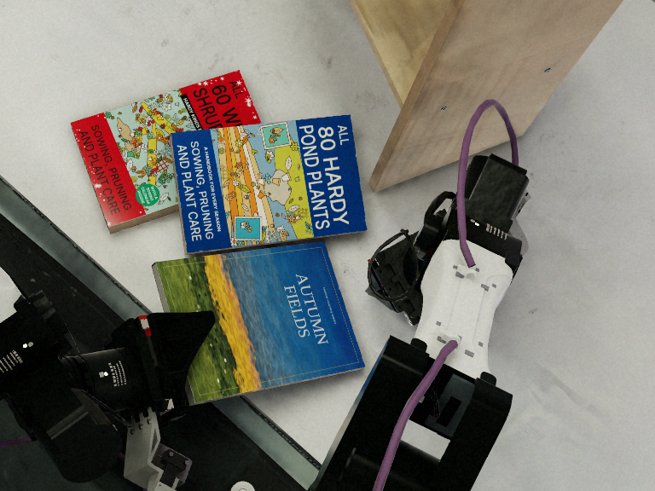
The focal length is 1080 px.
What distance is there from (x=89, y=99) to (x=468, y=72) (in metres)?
0.463

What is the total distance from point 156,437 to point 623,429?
519 mm

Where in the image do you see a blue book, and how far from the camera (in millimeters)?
(305, 190), 1165 millimeters

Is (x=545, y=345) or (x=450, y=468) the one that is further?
(x=545, y=345)

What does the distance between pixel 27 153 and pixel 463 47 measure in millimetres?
529

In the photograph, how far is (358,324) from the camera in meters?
1.171

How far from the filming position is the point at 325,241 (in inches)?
47.04

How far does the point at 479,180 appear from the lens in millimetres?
959

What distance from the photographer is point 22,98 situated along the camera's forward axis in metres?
1.200

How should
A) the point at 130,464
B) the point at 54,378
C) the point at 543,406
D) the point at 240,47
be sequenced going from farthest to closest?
the point at 240,47, the point at 543,406, the point at 130,464, the point at 54,378

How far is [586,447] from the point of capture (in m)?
1.163

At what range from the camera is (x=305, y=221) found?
45.75 inches

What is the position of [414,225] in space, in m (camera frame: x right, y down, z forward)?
(0.098, -0.023, 1.214)

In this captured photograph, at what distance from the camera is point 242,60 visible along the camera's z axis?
1.248m

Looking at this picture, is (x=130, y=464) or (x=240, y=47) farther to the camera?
(x=240, y=47)

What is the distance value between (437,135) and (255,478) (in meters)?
0.396

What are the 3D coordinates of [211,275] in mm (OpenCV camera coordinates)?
(-117, 30, 1081)

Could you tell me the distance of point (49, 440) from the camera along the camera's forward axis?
2.878 feet
